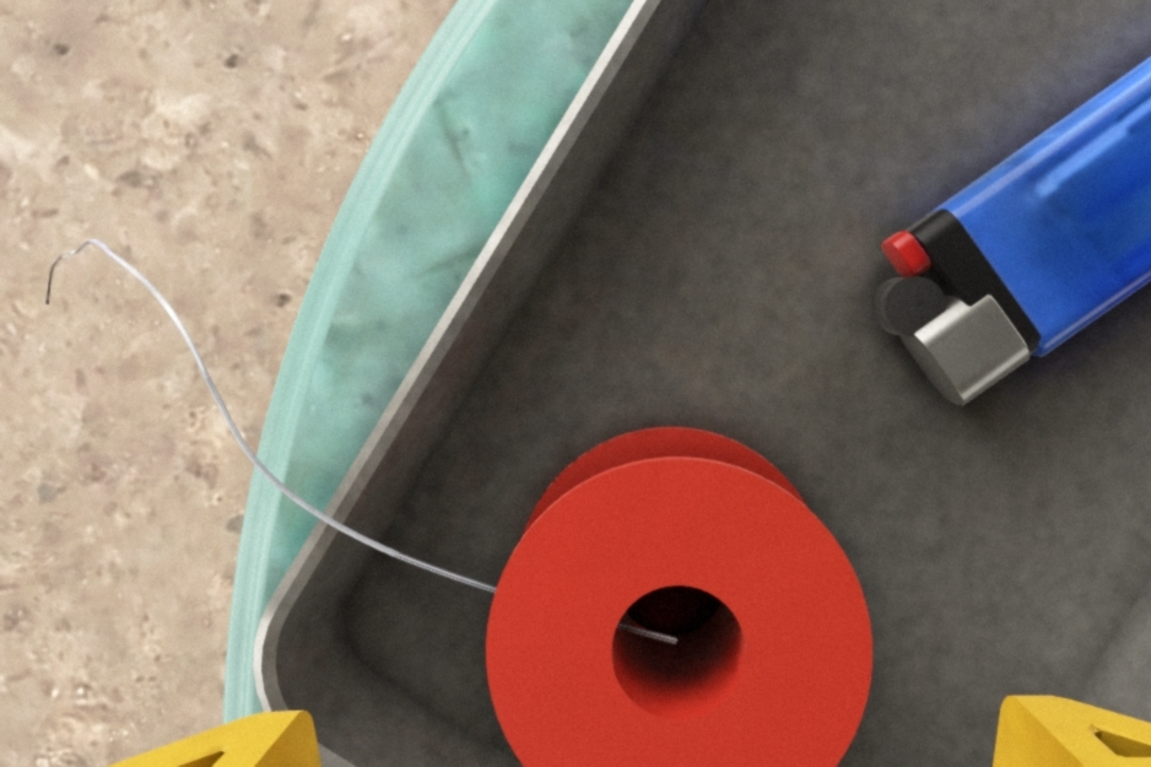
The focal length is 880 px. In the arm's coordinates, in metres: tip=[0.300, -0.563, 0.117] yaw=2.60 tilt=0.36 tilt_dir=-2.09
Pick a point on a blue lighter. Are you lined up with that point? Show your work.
Blue lighter: at (1055, 269)
Going straight down, the gripper lands at: (652, 590)
Gap right in the picture ~ 0.055 m
Gap up in the picture ~ 0.046 m
Picture right, in the arm's axes = (cos(yaw), sin(yaw)) = (cos(2.60), sin(2.60)) = (-0.857, 0.516)
Picture up, in the arm's axes = (-sin(yaw), cos(yaw)) = (-0.516, -0.857)
Move = gap right * picture right + gap up * picture up = 0.055 * (-0.857, 0.516) + 0.046 * (-0.516, -0.857) = (-0.071, -0.011) m
Target = tip + move = (0.300, -0.563) + (-0.071, -0.011) = (0.229, -0.574) m
Length of the move = sqrt((-0.071)**2 + (-0.011)**2) = 0.072 m
Lined up (within 0.02 m)? 0.072 >= 0.02, so no
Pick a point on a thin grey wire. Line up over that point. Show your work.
Thin grey wire: at (265, 471)
Going straight down, the gripper lands at: (652, 590)
Gap right in the picture ~ -0.051 m
Gap up in the picture ~ 0.022 m
Picture right, in the arm's axes = (cos(yaw), sin(yaw)) = (cos(2.60), sin(2.60)) = (-0.857, 0.516)
Picture up, in the arm's axes = (-sin(yaw), cos(yaw)) = (-0.516, -0.857)
Move = gap right * picture right + gap up * picture up = -0.051 * (-0.857, 0.516) + 0.022 * (-0.516, -0.857) = (0.032, -0.045) m
Target = tip + move = (0.300, -0.563) + (0.032, -0.045) = (0.332, -0.608) m
Length of the move = sqrt(0.032**2 + (-0.045)**2) = 0.055 m
Already lined up (within 0.02 m)? 0.055 >= 0.02, so no
